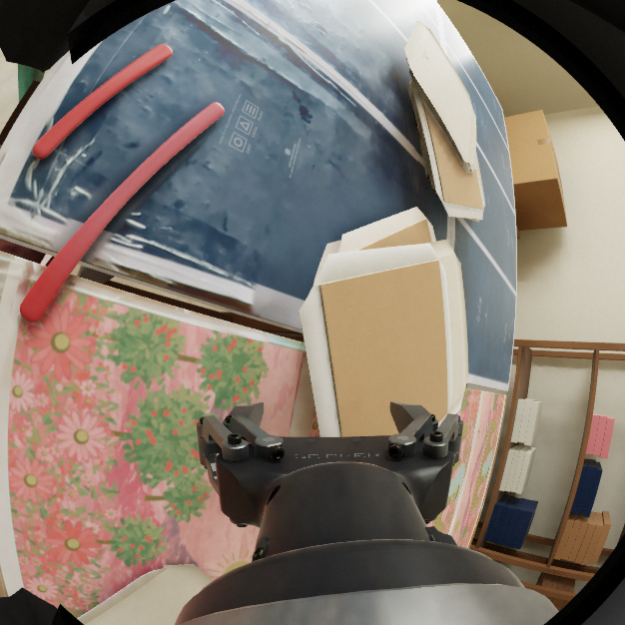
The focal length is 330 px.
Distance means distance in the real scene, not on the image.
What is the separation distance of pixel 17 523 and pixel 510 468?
6.302 ft

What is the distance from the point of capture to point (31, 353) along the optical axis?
134mm

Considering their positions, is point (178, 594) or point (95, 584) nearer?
point (95, 584)

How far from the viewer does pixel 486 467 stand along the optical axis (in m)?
0.698

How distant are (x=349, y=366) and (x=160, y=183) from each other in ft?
0.589

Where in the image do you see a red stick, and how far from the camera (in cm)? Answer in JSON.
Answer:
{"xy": [77, 246], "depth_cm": 14.8}

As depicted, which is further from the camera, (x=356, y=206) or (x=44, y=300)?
(x=356, y=206)

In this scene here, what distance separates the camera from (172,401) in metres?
0.194

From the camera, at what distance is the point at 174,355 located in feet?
0.644

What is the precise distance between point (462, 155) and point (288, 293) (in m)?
0.362

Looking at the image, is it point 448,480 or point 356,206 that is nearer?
point 448,480

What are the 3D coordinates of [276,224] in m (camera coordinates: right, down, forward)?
(-0.028, -0.069, 0.251)

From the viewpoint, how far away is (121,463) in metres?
0.168

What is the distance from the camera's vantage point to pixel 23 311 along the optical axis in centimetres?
12.8

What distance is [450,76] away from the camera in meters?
0.428

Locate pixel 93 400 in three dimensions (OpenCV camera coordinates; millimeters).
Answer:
(-128, 52, 159)

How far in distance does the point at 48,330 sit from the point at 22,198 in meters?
0.077

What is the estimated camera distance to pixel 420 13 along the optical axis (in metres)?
0.501
